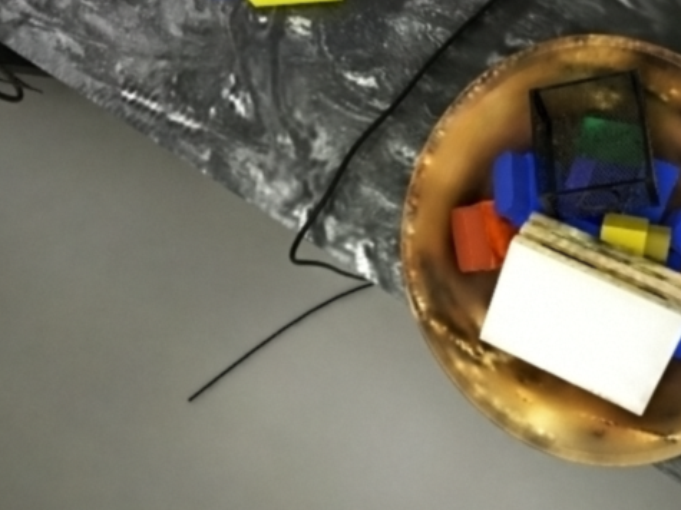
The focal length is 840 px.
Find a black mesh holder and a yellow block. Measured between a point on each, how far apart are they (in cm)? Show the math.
Black mesh holder: pixel (539, 106), depth ≈ 78.5 cm
Yellow block: pixel (624, 234), depth ≈ 72.6 cm
Offset across the image ≈ 13.5 cm
Depth offset = 78.5 - 72.6 = 5.9 cm
Distance = √(offset across the image² + depth offset²) = √(13.5² + 5.9²) = 14.7 cm
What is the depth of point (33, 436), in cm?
186.3
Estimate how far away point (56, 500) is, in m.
1.838
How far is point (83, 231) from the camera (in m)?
1.914
